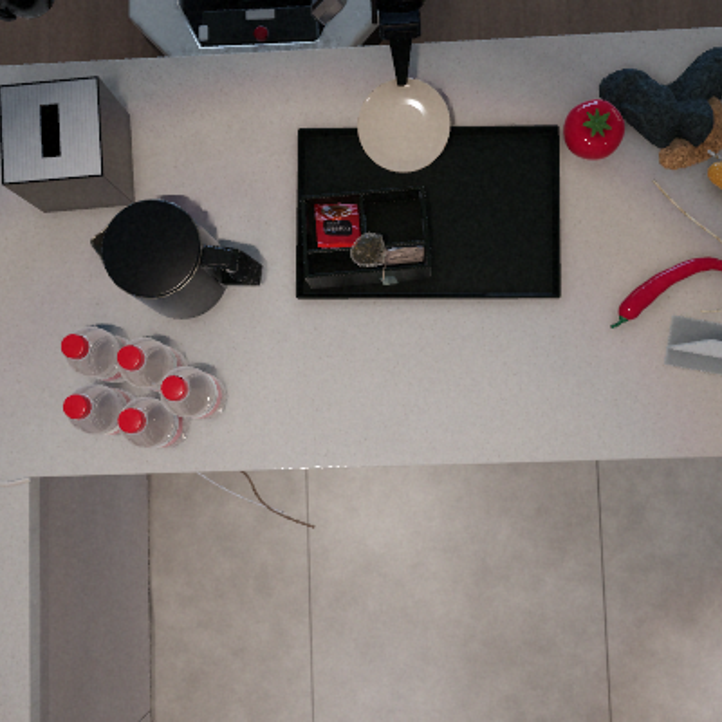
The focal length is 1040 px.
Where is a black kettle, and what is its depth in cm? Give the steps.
Position in the image: (163, 266)
Edges: (145, 304), (200, 226)
Span in pixels = √((200 - 145)² + (304 - 226)²) = 95 px
Physical span ≈ 12.3 cm
Distance = focal length · physical span / span in pixels = 1040 · 12.3 / 95 = 134.7 cm
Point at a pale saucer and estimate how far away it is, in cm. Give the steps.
Position in the image: (390, 111)
Edges: (357, 124), (449, 124)
Span in pixels = 449 - 357 = 92 px
Physical span ≈ 11.7 cm
Distance = focal length · physical span / span in pixels = 1040 · 11.7 / 92 = 132.3 cm
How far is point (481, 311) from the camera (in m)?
1.406
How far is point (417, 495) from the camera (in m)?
2.166
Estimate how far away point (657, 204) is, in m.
1.403
